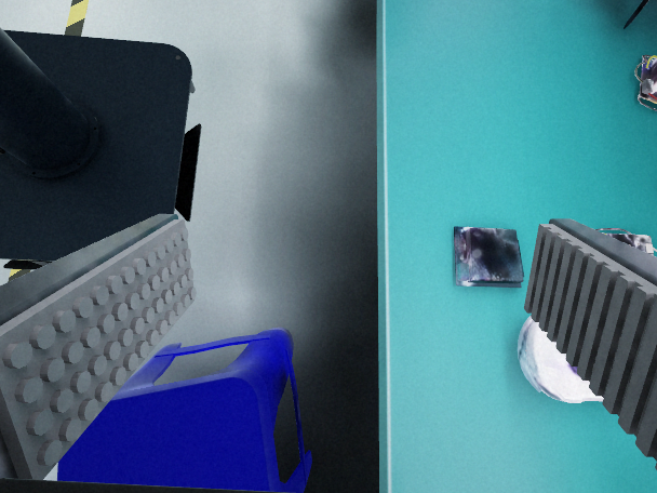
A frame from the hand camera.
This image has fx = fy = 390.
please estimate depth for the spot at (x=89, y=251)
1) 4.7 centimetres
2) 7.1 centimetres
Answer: 2
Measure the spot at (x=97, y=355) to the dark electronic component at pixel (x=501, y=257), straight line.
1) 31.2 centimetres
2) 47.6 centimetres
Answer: 1
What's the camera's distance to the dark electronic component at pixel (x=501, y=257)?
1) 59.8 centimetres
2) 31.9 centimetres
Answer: 2
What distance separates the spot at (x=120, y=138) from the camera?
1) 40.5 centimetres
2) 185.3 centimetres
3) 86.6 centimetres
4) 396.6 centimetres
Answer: 3
